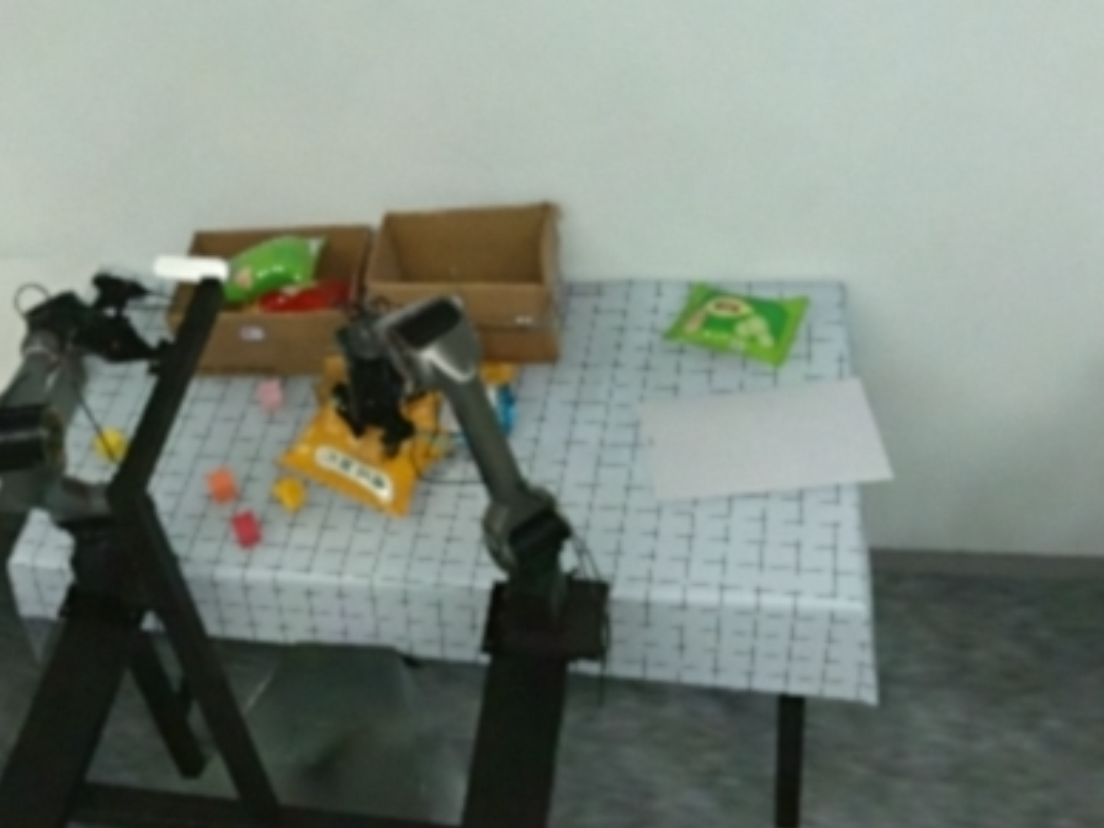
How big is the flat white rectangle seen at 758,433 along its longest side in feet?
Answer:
Around 1.1 ft
